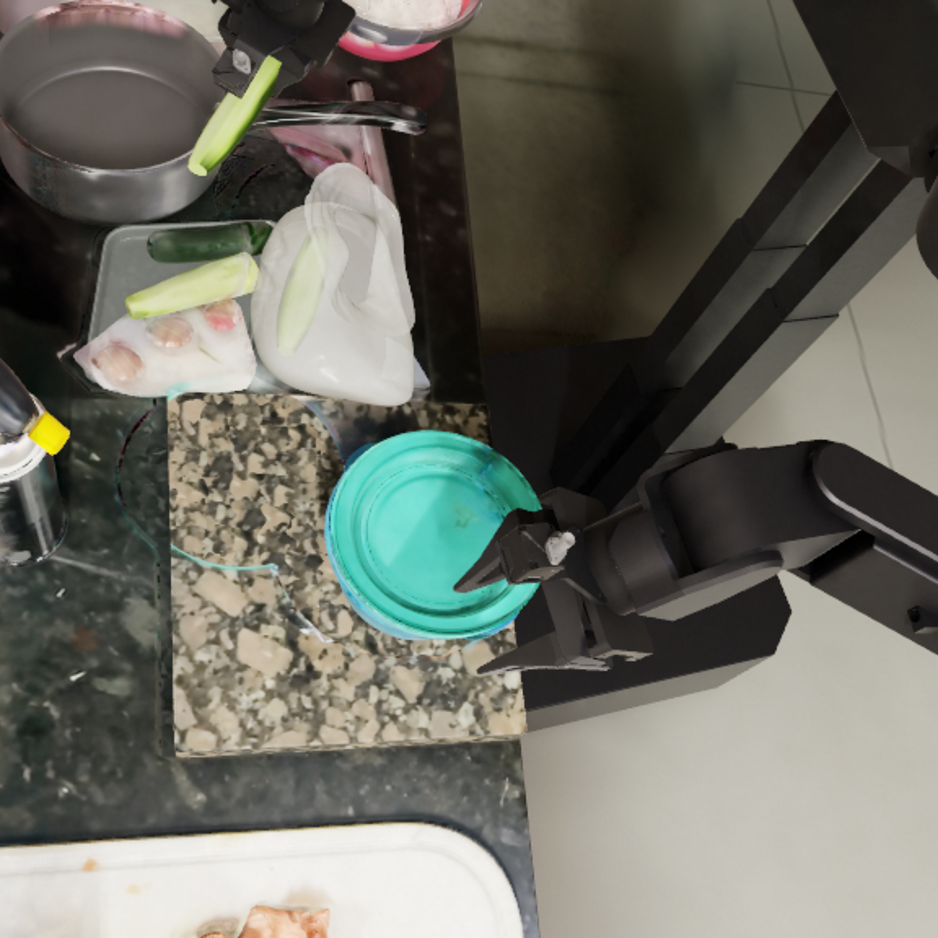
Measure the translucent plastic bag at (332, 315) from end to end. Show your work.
Real size ≈ 18.4 cm
Opposite edges: (310, 190), (348, 400)
Size in pixels = √((348 - 310)² + (400 - 190)²) = 213 px
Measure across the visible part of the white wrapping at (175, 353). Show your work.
Real size ≈ 15.0 cm
Opposite edges: (83, 367), (250, 342)
Size in pixels = √((250 - 83)² + (367 - 342)²) = 169 px
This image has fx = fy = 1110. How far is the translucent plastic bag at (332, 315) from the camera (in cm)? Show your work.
Depth = focal length · real size / size in pixels = 1110 · 18.4 / 213 = 95.9 cm
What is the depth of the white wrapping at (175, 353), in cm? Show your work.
Depth = focal length · real size / size in pixels = 1110 · 15.0 / 169 = 98.5 cm
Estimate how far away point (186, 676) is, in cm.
88.3
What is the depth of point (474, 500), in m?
0.90
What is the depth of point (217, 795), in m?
0.87
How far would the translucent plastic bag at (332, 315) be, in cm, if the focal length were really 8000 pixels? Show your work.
Depth = focal length · real size / size in pixels = 8000 · 18.4 / 213 = 691.1 cm
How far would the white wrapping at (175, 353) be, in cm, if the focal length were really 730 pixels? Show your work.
Depth = focal length · real size / size in pixels = 730 · 15.0 / 169 = 64.8 cm
